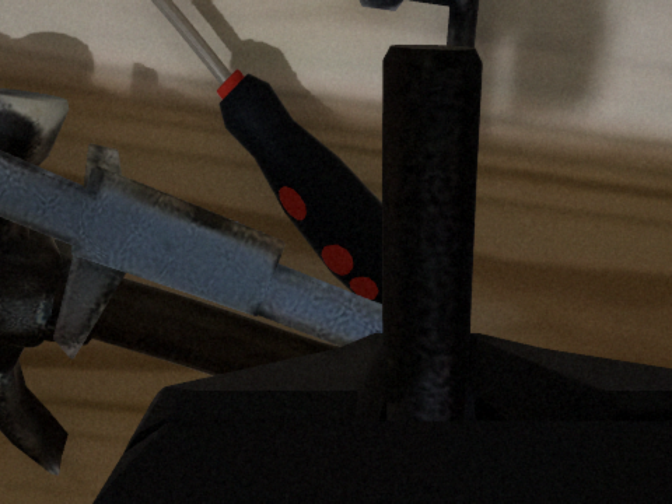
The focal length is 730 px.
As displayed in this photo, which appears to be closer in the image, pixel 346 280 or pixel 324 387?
pixel 324 387

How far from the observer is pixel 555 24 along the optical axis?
233 mm

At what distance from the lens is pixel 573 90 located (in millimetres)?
239

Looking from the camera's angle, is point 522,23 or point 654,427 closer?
point 654,427

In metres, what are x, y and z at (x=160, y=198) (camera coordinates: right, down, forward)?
(-0.053, -0.016, 0.225)

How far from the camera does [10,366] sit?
0.845ft

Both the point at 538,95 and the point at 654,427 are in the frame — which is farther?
the point at 538,95

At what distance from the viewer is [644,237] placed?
0.253 metres

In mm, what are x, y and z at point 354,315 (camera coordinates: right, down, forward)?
(6, 21, 236)

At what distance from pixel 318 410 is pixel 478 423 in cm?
1.3

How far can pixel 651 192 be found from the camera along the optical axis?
0.247 m

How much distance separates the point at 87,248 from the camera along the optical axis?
0.763 ft

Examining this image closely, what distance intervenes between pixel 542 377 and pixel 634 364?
0.011 metres

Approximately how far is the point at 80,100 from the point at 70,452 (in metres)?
0.142

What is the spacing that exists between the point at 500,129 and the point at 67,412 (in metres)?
0.199

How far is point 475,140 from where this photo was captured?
12.0cm

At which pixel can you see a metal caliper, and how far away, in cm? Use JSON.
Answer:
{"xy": [179, 248], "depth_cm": 23.1}

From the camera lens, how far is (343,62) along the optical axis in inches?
9.55
